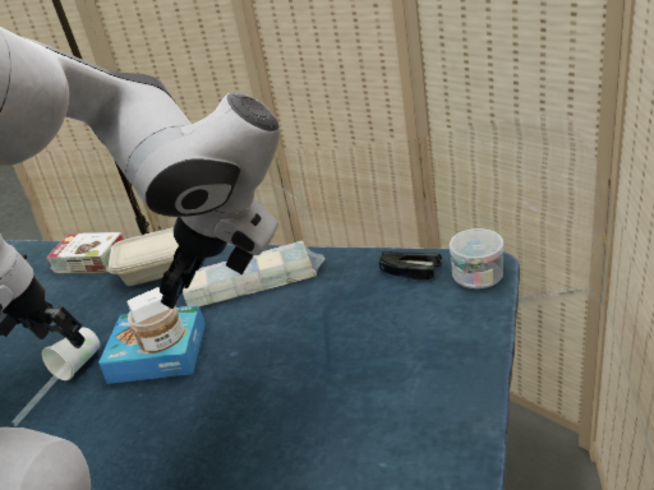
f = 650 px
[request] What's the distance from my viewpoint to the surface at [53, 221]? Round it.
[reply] 233 centimetres from the camera.
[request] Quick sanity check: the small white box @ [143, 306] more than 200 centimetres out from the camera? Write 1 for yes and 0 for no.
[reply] 0
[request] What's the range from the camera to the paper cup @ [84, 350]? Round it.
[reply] The paper cup @ [84, 350] sits about 120 centimetres away.
